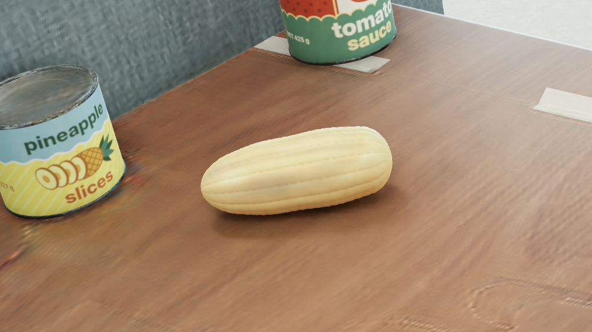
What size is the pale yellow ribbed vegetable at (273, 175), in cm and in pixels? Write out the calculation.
True size: about 8.7 cm
Edges: (201, 188), (391, 156)
Size in pixels = sqrt((391 - 201)^2 + (188 - 156)^2) = 193 px
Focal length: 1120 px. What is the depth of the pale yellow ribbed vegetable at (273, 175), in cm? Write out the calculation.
Distance from the camera = focal length * true size / size in pixels = 1120 * 8.7 / 193 = 50.5 cm
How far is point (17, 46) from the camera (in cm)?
59.3
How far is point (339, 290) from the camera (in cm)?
45.4
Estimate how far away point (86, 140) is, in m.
0.55
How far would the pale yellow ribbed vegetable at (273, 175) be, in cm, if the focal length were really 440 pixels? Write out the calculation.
Distance from the camera = focal length * true size / size in pixels = 440 * 8.7 / 193 = 19.8 cm
